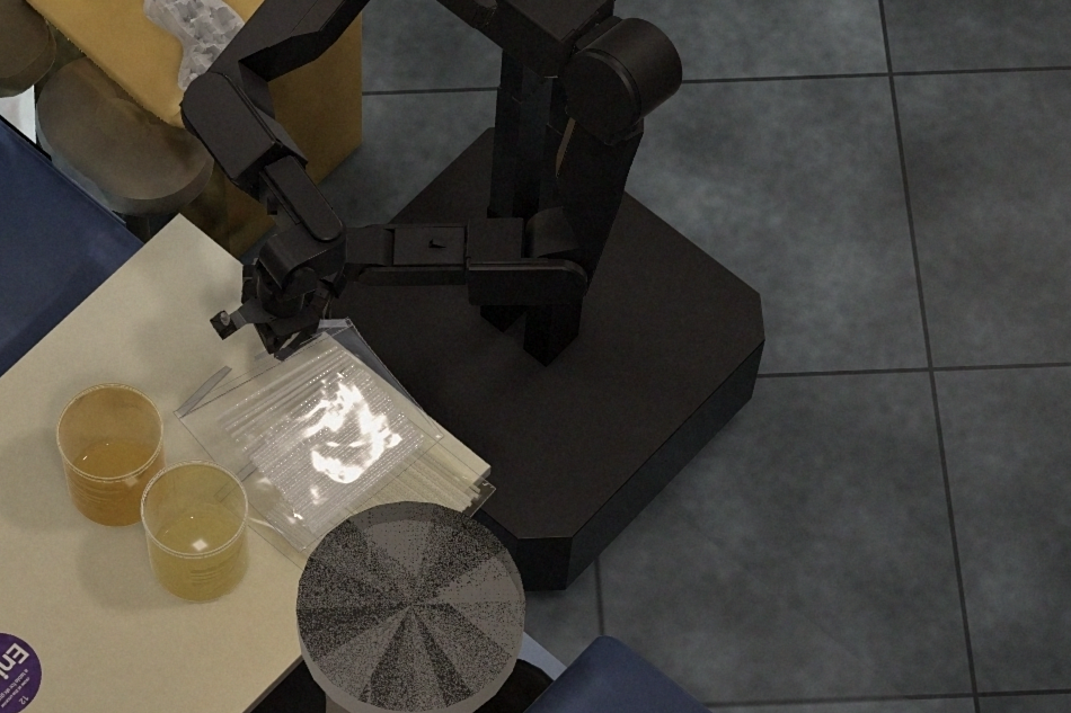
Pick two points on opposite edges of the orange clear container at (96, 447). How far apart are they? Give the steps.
True size ≈ 20.6 cm
Edge pixels: (105, 383), (117, 527)
Size in pixels = √((117 − 105)² + (527 − 383)²) = 144 px
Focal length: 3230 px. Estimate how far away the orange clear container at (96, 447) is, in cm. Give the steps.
Depth = focal length × true size ÷ size in pixels = 3230 × 20.6 ÷ 144 = 462.1 cm
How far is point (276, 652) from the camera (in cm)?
435.4
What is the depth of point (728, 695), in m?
5.270
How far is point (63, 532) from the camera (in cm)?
443.7
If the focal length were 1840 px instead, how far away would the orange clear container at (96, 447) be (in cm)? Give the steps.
Depth = focal length × true size ÷ size in pixels = 1840 × 20.6 ÷ 144 = 263.2 cm
